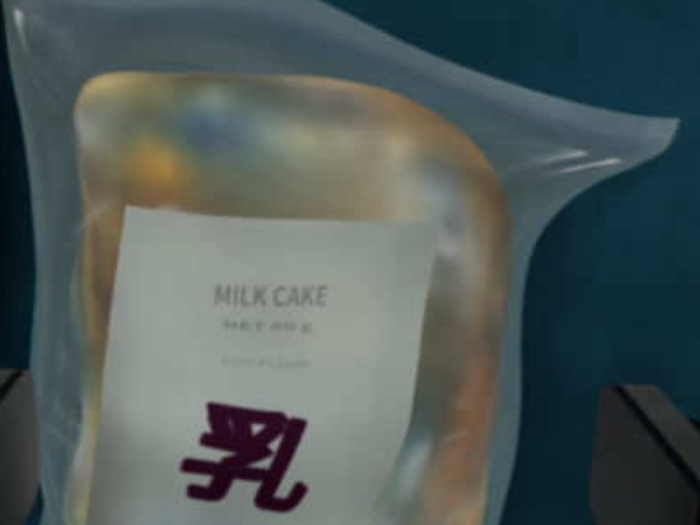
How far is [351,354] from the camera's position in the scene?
136 mm

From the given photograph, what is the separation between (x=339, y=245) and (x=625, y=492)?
0.052 m

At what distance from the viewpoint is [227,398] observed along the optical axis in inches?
5.53

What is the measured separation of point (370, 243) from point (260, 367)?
0.024m

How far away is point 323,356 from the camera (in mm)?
136

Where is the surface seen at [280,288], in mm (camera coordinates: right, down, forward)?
(-10, 4, 133)

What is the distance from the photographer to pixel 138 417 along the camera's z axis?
14.2 cm

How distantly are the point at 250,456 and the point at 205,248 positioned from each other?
0.110 ft

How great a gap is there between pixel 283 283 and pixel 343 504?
0.037 metres

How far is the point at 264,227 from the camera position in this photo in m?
0.132

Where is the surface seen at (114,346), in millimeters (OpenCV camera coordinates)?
(-35, 12, 140)

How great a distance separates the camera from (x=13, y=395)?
0.434 ft

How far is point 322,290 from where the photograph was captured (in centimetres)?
13.3

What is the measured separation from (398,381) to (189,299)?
32mm

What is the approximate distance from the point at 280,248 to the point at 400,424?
0.105 feet

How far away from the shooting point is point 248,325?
0.442 ft

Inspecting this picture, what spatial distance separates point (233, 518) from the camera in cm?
14.6

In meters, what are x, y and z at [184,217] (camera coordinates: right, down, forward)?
(-0.023, -0.006, 0.133)
